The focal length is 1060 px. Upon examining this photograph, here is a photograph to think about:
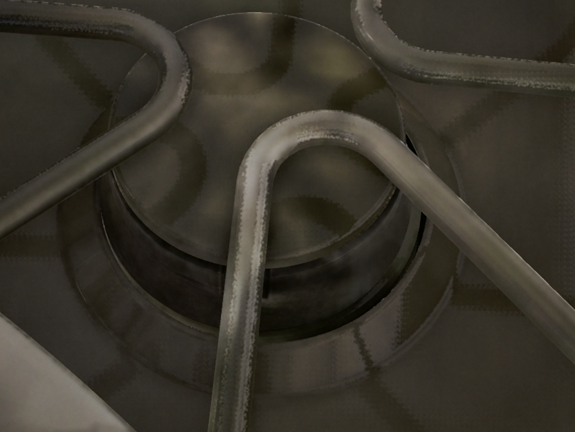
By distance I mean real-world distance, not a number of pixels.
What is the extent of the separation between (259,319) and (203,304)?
0.047 metres

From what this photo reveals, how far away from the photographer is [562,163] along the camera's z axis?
0.269 m

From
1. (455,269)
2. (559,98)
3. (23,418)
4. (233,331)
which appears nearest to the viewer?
(23,418)

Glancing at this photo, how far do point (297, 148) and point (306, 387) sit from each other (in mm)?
60

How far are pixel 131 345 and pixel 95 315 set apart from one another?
0.038 feet

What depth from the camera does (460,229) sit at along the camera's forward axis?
19.4 centimetres

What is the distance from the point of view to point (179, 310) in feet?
0.773

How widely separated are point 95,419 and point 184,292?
141 mm

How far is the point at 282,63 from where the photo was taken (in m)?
0.238

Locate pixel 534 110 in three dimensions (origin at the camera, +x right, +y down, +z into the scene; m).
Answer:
(0.064, -0.027, 0.276)

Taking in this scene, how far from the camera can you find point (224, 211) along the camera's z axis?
0.220m

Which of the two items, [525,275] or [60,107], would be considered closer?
[525,275]

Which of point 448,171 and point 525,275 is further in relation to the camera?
point 448,171

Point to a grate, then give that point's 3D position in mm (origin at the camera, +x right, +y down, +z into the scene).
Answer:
(245,337), at (-7, 21, 182)

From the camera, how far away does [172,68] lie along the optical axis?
0.688 feet

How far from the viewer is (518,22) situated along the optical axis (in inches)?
11.43

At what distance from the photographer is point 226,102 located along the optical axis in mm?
232

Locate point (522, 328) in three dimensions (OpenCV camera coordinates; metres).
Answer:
(0.054, 0.026, 0.246)
